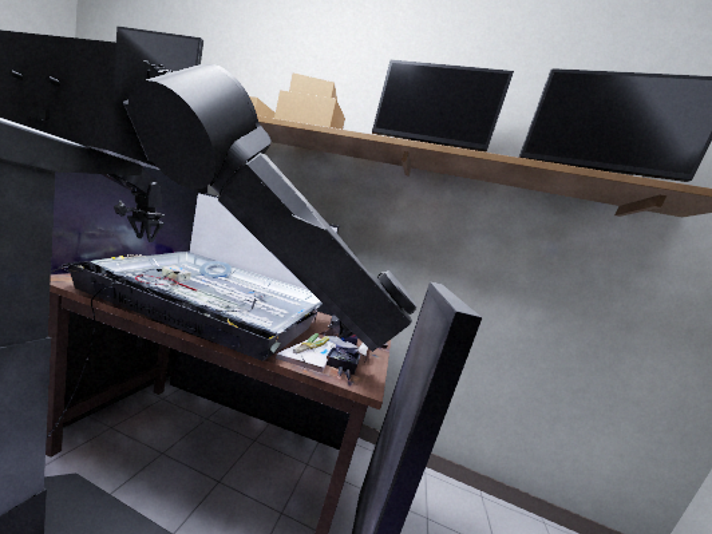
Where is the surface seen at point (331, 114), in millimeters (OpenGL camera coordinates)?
(-131, 655, -1437)

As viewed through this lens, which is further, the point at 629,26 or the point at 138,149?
the point at 629,26

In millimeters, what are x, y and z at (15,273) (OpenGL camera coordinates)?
(-419, -11, -329)

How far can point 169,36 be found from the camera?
1696 mm

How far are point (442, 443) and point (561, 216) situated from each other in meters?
1.259

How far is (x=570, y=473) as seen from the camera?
1436 mm

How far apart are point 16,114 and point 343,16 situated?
1.661 m

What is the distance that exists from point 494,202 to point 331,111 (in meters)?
0.856

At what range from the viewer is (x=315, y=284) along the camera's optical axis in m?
0.431

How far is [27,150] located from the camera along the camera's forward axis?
0.321 m

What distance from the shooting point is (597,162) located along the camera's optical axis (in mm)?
1283

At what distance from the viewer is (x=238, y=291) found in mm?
1107

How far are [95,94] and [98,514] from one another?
3.199 feet

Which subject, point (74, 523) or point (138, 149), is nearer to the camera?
point (138, 149)

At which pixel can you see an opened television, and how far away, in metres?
(139,267), 1.077 metres

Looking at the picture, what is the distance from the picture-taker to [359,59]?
1646mm

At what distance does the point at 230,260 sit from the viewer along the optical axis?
4.277 feet

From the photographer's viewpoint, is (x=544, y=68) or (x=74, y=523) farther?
(x=544, y=68)
